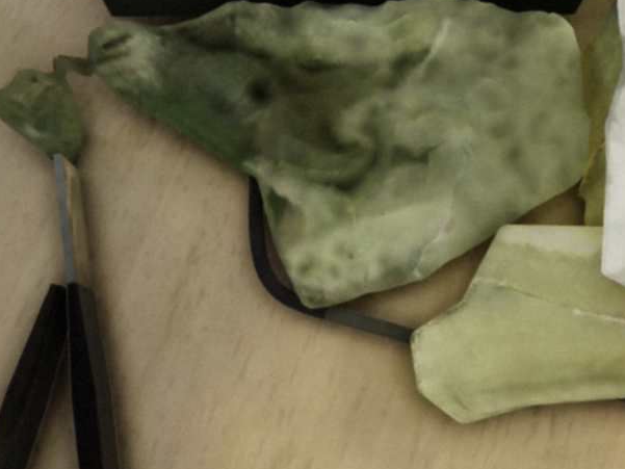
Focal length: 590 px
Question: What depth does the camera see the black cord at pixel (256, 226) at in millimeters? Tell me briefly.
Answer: I'd estimate 246 millimetres.

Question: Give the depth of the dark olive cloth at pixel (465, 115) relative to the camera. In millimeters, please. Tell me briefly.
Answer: Roughly 216 millimetres.

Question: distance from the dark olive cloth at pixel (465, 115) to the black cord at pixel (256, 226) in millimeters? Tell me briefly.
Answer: They're about 94 millimetres apart.

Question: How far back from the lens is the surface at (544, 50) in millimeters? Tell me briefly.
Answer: Roughly 227 millimetres from the viewpoint.

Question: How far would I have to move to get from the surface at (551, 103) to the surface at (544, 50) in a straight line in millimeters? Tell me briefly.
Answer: It comes to 22 millimetres.

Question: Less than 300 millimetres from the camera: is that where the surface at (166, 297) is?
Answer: yes

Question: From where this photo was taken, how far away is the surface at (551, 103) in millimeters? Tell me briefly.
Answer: Around 221 millimetres.

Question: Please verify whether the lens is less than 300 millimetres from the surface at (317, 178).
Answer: yes

